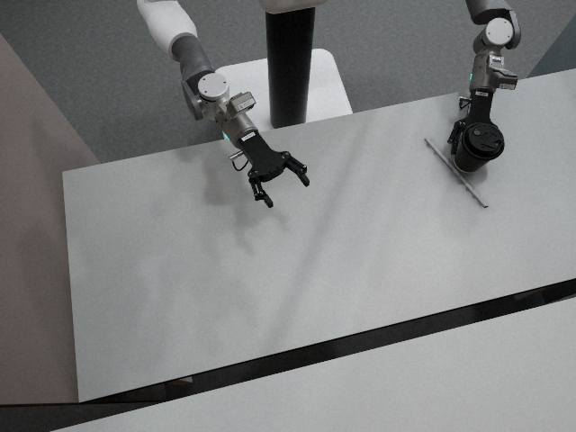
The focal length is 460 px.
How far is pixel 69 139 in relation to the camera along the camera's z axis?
114.5 cm

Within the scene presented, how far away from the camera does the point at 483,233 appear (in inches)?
39.50

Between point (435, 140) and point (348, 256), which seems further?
point (435, 140)

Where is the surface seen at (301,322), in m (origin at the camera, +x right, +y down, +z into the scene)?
(0.026, 0.215, 0.927)

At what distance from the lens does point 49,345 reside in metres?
0.805

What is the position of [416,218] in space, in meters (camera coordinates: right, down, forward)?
(0.282, 0.005, 1.014)

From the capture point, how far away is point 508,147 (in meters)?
1.084

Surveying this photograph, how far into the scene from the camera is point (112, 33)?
2.126 m

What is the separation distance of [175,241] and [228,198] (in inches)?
5.86

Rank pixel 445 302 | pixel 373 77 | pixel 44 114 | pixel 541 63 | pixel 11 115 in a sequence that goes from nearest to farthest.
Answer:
pixel 11 115 → pixel 445 302 → pixel 44 114 → pixel 541 63 → pixel 373 77

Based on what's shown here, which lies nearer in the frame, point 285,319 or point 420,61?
point 285,319

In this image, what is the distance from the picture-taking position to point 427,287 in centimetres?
95.8

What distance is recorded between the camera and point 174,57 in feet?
3.323

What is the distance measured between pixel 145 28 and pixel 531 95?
1.713m

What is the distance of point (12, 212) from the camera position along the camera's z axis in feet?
2.542

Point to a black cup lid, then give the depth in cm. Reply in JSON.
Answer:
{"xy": [479, 150], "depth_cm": 94.7}

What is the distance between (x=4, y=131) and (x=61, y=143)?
0.895 feet

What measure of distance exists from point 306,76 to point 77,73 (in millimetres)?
1206
